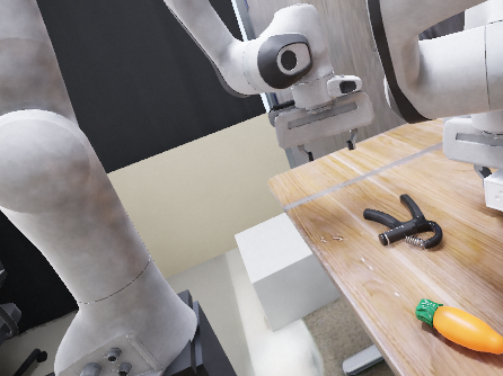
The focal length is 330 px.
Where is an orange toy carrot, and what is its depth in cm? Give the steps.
Position in the image: (469, 337)
Edges: (454, 342), (468, 313)
Span in pixels = √((468 − 454)² + (342 − 313)²) = 32 px
Actual span ≈ 3.7 cm
Depth = focal length × actual span ÷ span in pixels = 330 × 3.7 ÷ 32 = 38.2 cm
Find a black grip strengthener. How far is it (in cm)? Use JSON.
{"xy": [413, 226], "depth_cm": 57.2}
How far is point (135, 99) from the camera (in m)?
1.914
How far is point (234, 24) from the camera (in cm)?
191.4
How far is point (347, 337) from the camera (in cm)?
143.2
